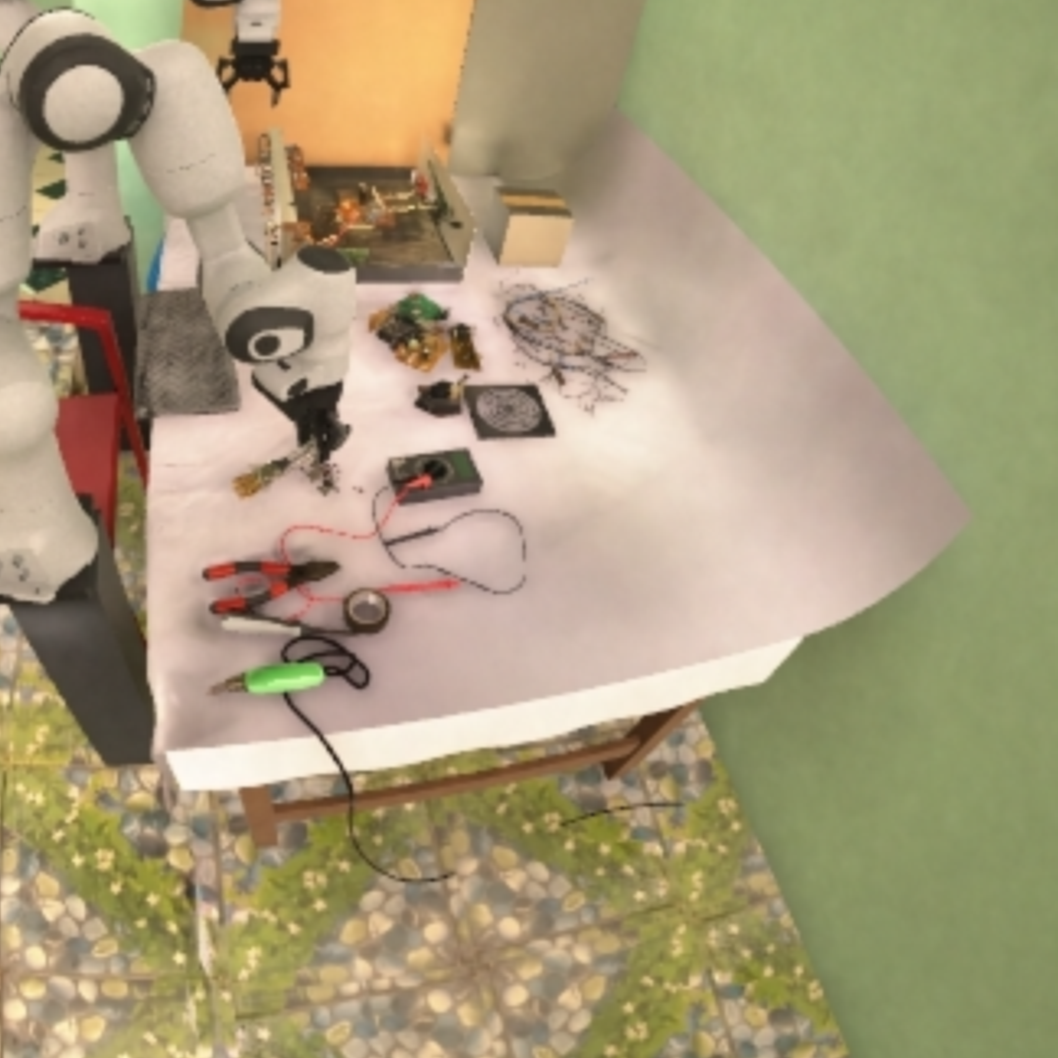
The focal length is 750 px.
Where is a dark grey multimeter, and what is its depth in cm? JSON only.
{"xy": [422, 475], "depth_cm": 113.3}
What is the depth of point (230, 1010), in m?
1.07
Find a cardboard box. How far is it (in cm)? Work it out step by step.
Position in the image: (527, 230)
Endpoints: (487, 224), (567, 231)
Span in pixels = √((567 - 487)² + (231 - 224)²) = 80 px
True span ≈ 18.2 cm
Depth = focal length × true span / span in pixels = 750 × 18.2 / 80 = 170.6 cm
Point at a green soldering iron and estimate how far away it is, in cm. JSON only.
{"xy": [292, 680], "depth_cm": 86.7}
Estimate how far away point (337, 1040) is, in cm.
107.1
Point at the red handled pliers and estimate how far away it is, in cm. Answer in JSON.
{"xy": [311, 569], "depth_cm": 100.3}
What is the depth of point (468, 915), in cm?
129.5
